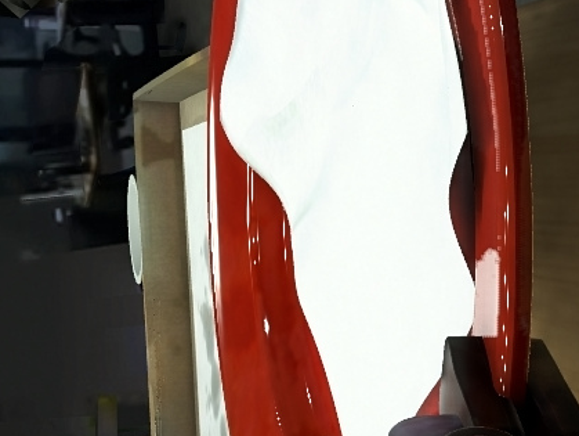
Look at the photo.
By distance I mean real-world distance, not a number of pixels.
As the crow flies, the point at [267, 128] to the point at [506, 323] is 21.3 centimeters.
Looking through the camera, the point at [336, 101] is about 28.0 centimeters away.
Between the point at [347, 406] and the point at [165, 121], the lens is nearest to the point at [347, 406].
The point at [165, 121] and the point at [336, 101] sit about 73.7 centimeters from each other.
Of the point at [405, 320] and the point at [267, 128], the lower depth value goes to the point at [405, 320].
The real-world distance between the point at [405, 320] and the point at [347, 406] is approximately 5.7 centimeters.
